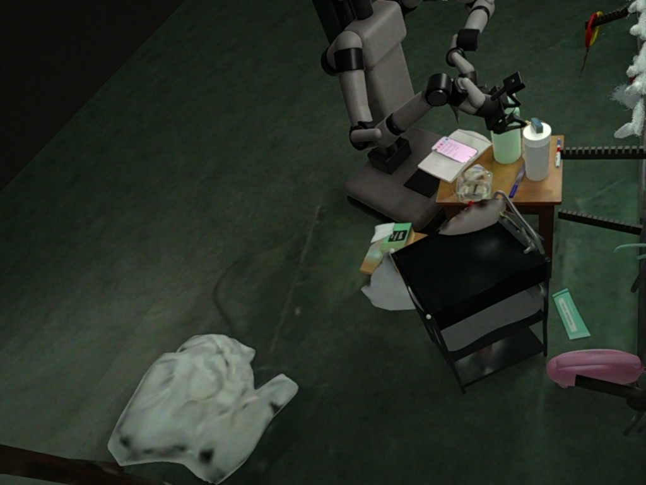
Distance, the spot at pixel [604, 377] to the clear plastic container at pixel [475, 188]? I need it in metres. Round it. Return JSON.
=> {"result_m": 0.6}
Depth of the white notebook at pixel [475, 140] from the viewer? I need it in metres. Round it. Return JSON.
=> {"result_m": 1.5}
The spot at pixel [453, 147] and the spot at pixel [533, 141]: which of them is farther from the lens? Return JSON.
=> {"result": "spot at pixel [453, 147]"}
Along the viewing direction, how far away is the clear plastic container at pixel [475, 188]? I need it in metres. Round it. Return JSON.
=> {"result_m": 1.4}
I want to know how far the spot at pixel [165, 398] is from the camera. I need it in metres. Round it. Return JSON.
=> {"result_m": 1.7}
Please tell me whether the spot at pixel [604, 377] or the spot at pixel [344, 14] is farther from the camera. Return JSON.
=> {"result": "spot at pixel [344, 14]"}
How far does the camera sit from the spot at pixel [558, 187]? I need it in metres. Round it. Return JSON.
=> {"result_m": 1.3}
